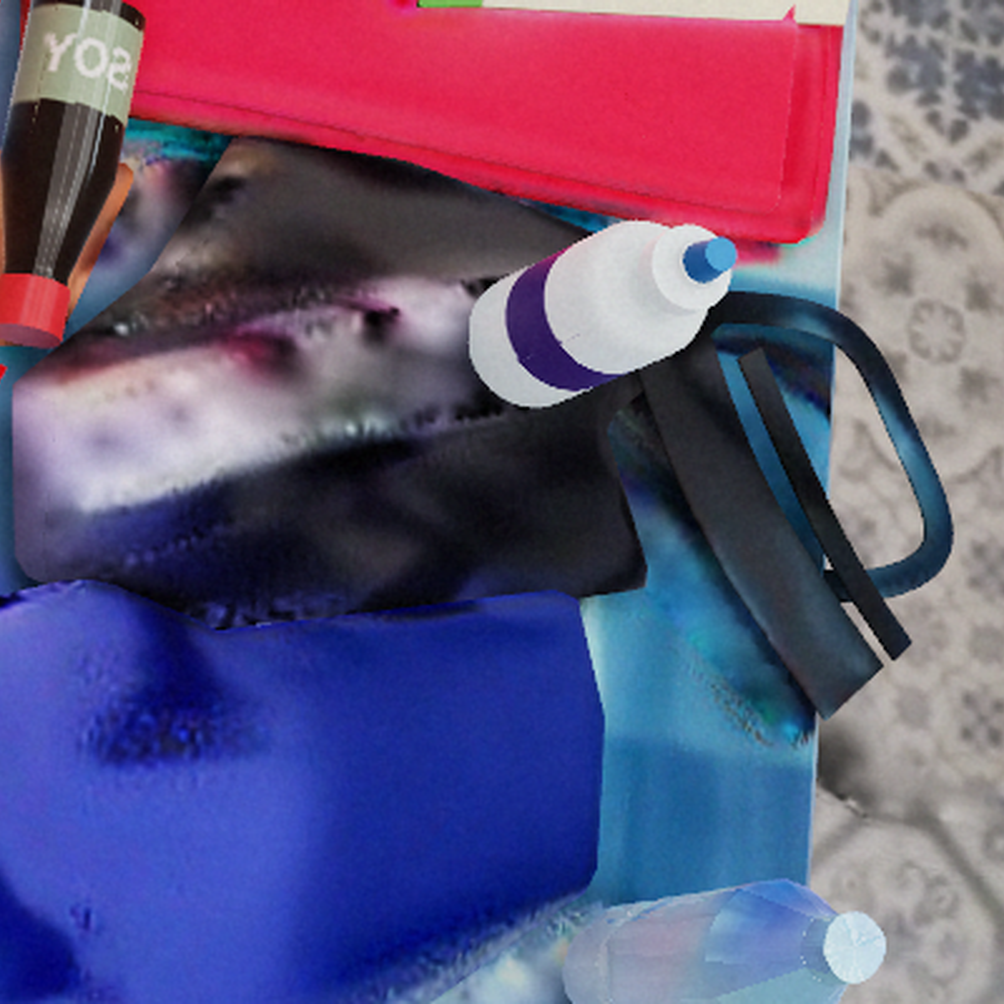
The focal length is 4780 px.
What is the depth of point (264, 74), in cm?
207.2
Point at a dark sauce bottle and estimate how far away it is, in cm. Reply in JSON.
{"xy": [43, 244], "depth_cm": 199.7}
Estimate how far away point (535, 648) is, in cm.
204.4
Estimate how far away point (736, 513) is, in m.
2.121
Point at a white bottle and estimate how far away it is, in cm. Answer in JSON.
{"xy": [643, 320], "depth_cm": 195.3}
